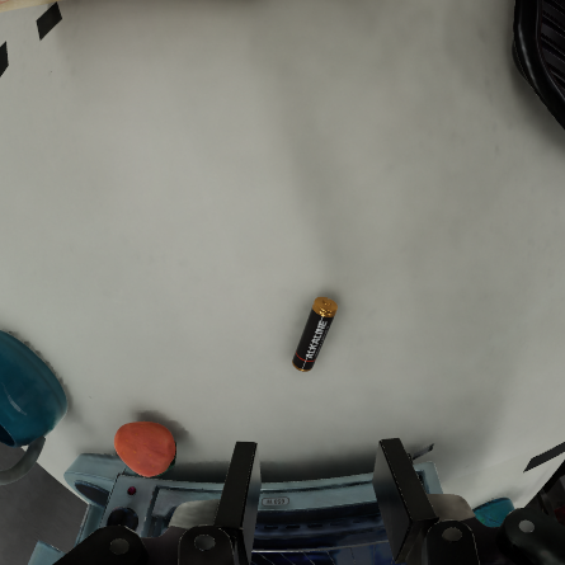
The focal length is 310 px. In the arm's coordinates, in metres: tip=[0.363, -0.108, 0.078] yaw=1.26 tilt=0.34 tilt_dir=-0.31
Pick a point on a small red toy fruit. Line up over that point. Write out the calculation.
Small red toy fruit: at (133, 445)
Going straight down, the gripper lands at: (311, 317)
Offset right in the image: about -0.141 m
Offset up in the image: about -0.111 m
Image right, in the arm's axes = (cos(yaw), sin(yaw)) = (cos(1.26), sin(1.26)) = (0.306, 0.952)
Image up, in the arm's axes = (-sin(yaw), cos(yaw)) = (-0.952, 0.306)
Move = offset right * image right + offset up * image up = -0.141 * (0.306, 0.952) + (-0.111) * (-0.952, 0.306) = (0.063, -0.168) m
Goal = tip + move = (0.363, -0.108) + (0.063, -0.168) = (0.426, -0.276) m
Length of the move = sqrt(0.063^2 + (-0.168)^2) = 0.179 m
Already lined up (within 0.02 m)? 0.179 >= 0.02, so no
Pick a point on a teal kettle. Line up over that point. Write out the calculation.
Teal kettle: at (17, 398)
Going straight down, the gripper lands at: (311, 317)
Offset right in the image: about -0.250 m
Offset up in the image: about -0.071 m
Image right, in the arm's axes = (cos(yaw), sin(yaw)) = (cos(1.26), sin(1.26)) = (0.306, 0.952)
Image up, in the arm's axes = (-sin(yaw), cos(yaw)) = (-0.952, 0.306)
Move = offset right * image right + offset up * image up = -0.250 * (0.306, 0.952) + (-0.071) * (-0.952, 0.306) = (-0.009, -0.260) m
Goal = tip + move = (0.363, -0.108) + (-0.009, -0.260) = (0.354, -0.368) m
Length of the move = sqrt((-0.009)^2 + (-0.260)^2) = 0.260 m
Already lined up (within 0.02 m)? 0.260 >= 0.02, so no
